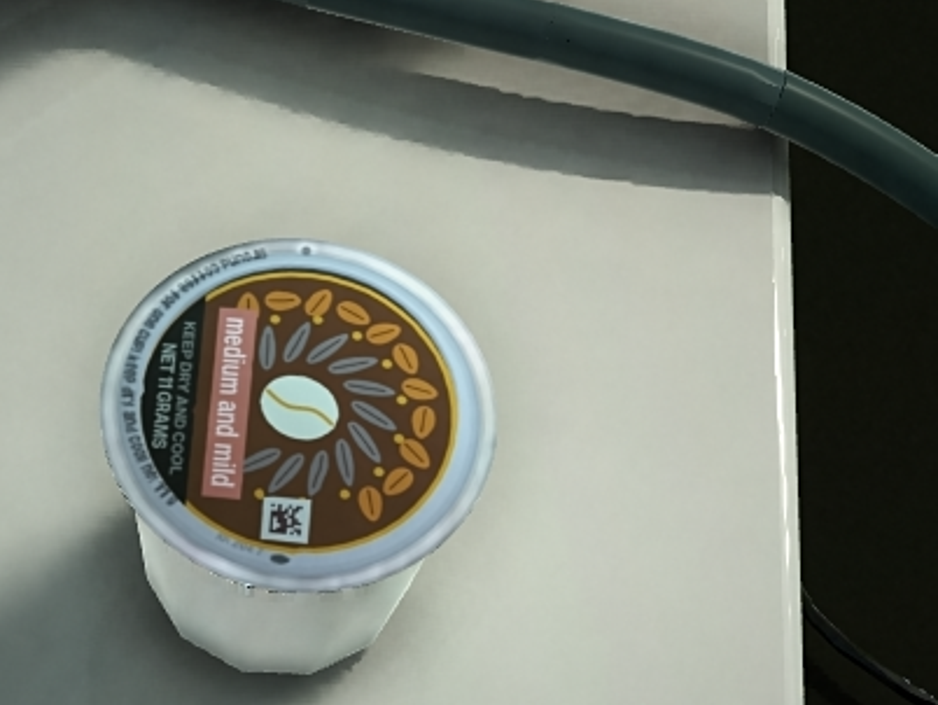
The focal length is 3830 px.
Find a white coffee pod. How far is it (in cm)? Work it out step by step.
Pixel: (288, 440)
Opposite edges: (160, 599), (407, 270)
Apparent span = sqrt((407 - 160)**2 + (599 - 270)**2) = 411 px
Real span ~ 5.4 cm
Distance = focal length * real span / apparent span = 3830 * 5.4 / 411 = 50.3 cm
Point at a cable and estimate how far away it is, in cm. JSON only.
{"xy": [558, 45], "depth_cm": 54.8}
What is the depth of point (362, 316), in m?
0.490
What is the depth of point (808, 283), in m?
1.536
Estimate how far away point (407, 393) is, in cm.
48.6
